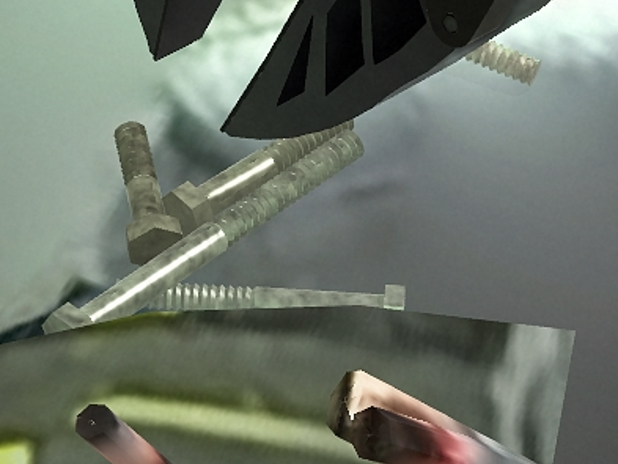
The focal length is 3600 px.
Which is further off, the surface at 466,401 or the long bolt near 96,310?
the long bolt near 96,310
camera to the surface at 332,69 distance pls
approx. 50.0 centimetres
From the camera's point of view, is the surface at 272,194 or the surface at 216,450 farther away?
the surface at 272,194
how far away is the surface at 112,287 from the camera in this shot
approx. 57.7 centimetres
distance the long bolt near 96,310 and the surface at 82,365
approx. 12.4 centimetres
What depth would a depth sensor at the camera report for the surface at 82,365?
approx. 44.7 centimetres
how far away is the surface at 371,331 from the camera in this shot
approx. 44.8 centimetres
